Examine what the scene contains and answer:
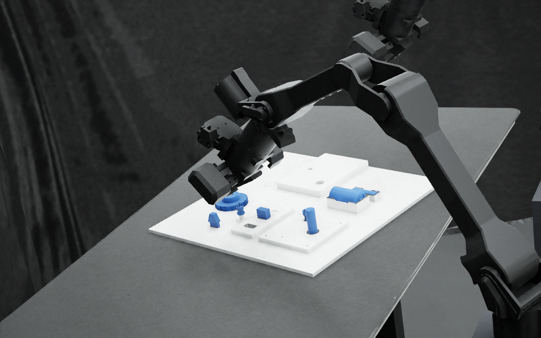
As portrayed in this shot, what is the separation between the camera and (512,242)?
1.317 m

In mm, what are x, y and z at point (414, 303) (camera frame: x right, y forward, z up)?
(413, 2922, -386)

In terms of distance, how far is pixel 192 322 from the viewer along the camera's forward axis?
1.526 meters

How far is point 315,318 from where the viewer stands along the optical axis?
4.869 ft

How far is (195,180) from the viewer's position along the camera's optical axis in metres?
1.620

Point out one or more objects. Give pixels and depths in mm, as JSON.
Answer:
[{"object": "large blue cylinder", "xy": [353, 195], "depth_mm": 1774}]

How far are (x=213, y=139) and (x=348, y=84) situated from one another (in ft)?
1.070

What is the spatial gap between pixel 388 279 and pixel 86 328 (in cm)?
46.5

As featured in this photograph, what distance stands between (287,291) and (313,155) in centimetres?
54.9

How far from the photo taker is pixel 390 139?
2.089 m

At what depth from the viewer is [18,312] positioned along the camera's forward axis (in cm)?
163.8

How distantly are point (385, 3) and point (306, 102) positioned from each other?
0.437 meters

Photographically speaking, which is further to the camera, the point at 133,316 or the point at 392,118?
the point at 133,316

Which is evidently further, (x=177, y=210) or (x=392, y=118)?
(x=177, y=210)

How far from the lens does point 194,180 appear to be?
1.621 meters

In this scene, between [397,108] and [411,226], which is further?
[411,226]

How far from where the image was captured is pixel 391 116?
1338mm

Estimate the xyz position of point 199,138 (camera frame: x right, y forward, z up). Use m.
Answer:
(-0.115, 1.655, 0.050)
